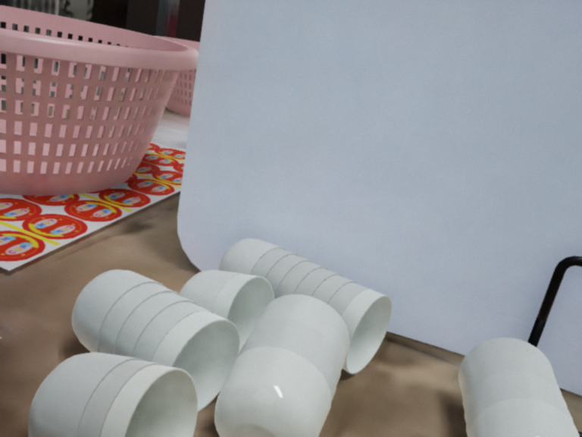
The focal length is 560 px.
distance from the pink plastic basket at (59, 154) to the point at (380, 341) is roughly 0.399 metres
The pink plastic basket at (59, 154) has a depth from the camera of 0.567 metres.
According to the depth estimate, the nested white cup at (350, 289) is 0.299 metres from the camera.
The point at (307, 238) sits 0.354 metres from the camera.
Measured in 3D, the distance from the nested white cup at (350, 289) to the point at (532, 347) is 0.093 metres.
